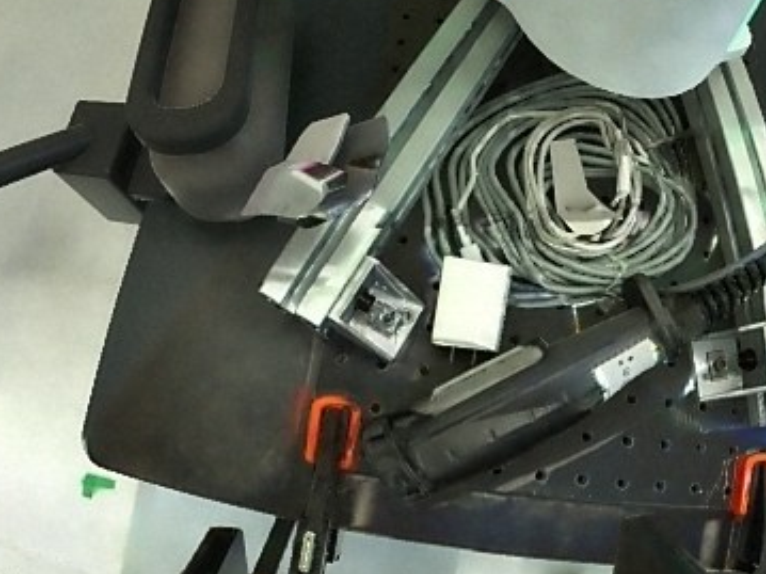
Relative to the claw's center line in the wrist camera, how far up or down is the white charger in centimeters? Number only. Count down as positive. -4.0
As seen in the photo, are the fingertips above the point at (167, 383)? no
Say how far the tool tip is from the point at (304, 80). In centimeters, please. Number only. 35.5
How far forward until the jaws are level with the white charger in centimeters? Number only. 18.5
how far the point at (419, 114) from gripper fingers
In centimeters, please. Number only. 27.3
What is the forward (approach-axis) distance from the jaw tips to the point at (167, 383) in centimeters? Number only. 21.6
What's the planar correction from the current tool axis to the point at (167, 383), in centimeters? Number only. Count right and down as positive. (-14.4, 1.3)
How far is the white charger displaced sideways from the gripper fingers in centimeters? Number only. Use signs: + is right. 3.7
